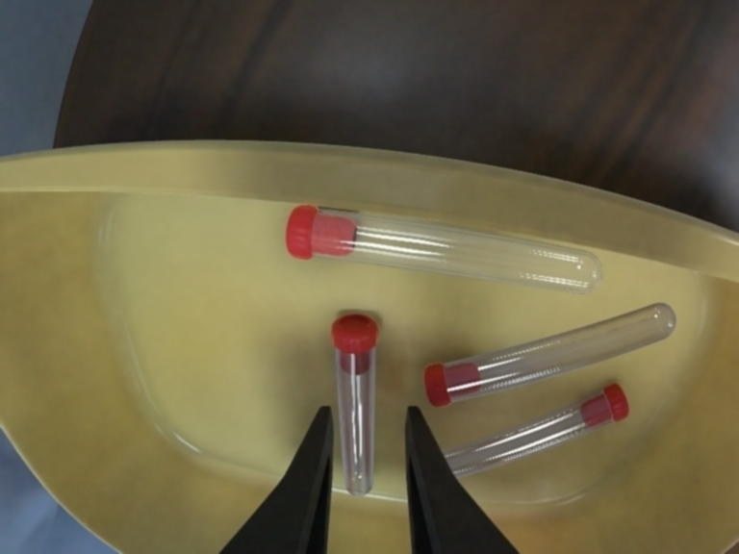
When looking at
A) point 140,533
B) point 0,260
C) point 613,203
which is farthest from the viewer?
point 140,533

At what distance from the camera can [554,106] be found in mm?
78

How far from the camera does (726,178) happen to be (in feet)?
0.243

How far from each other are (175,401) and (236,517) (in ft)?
0.191

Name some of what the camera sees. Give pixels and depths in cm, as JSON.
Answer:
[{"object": "red capped test tube", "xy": [352, 425], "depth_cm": 11.1}]

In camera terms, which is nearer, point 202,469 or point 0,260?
point 0,260

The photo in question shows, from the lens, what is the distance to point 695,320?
0.092 meters

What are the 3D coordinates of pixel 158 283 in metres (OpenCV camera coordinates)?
(-0.073, 0.002, 0.115)

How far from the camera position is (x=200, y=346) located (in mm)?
123

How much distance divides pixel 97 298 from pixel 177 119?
74 millimetres

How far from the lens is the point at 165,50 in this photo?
0.083 m

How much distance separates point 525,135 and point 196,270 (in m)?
0.103

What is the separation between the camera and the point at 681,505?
84 mm

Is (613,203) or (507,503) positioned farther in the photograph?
(507,503)

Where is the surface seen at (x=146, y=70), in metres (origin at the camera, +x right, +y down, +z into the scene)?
(-0.067, -0.062, 0.086)

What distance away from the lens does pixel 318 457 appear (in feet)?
0.280

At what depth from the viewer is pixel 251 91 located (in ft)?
0.285

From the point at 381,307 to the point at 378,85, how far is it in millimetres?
60
